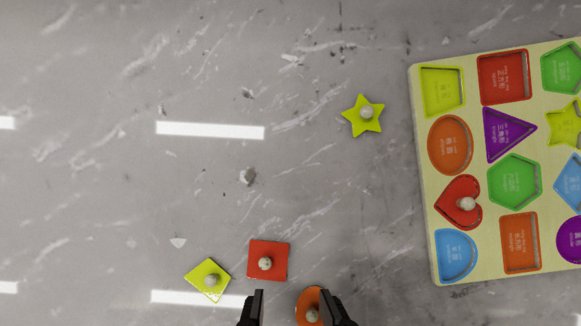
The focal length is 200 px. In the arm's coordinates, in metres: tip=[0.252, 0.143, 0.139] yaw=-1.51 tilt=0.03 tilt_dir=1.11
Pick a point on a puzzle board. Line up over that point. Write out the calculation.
Puzzle board: pixel (530, 153)
Spot straight below the gripper: (289, 273)
Error right in the picture ≈ 0.234 m
Error up in the picture ≈ 0.124 m
Picture right, in the arm's axes = (cos(yaw), sin(yaw)) = (cos(-1.51), sin(-1.51)) = (0.061, -0.998)
Picture up, in the arm's axes = (-sin(yaw), cos(yaw)) = (0.998, 0.061)
Move = error right · picture right + error up · picture up = 0.234 · (0.061, -0.998) + 0.124 · (0.998, 0.061) = (0.138, -0.226) m
New position = tip + move = (0.252, 0.143) + (0.138, -0.226) = (0.390, -0.083) m
Length of the move = √(0.138² + (-0.226)²) = 0.265 m
Lined up before moving (within 0.02 m)? 0.265 ≥ 0.02, so no
